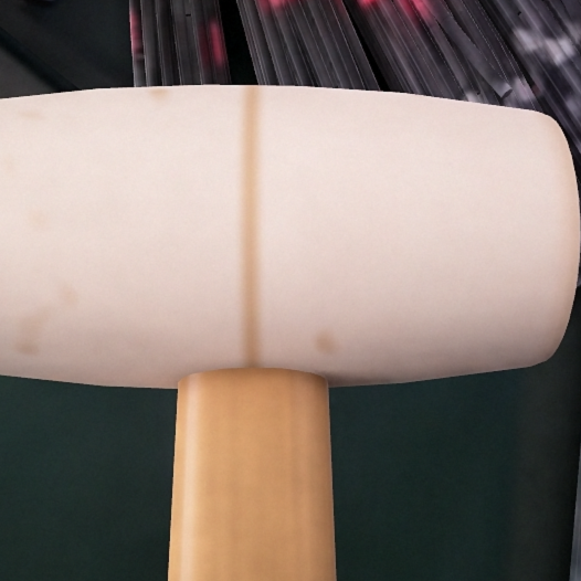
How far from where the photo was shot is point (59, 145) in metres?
0.108

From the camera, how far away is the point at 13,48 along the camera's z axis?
239mm

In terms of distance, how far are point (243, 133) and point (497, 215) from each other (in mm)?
34

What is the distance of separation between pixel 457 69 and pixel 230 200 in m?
0.129

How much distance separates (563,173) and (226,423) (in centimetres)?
5.4

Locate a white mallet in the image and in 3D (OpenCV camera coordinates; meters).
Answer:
(284, 201), at (-0.001, -0.011, 0.105)

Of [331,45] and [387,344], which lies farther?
[331,45]

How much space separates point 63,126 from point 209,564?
0.189ft

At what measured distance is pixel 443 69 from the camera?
215 mm

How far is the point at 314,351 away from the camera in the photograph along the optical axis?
0.111 metres

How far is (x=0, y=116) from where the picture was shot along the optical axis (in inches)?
4.43

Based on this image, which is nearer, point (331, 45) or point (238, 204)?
point (238, 204)

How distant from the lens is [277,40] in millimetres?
222

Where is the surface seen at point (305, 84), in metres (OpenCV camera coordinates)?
(0.004, -0.053, 0.220)

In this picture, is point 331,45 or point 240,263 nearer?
point 240,263

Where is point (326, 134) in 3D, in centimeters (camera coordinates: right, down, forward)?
(0.5, -2.0, 10.8)

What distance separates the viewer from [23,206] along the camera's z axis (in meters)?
0.105

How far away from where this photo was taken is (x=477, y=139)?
0.362ft
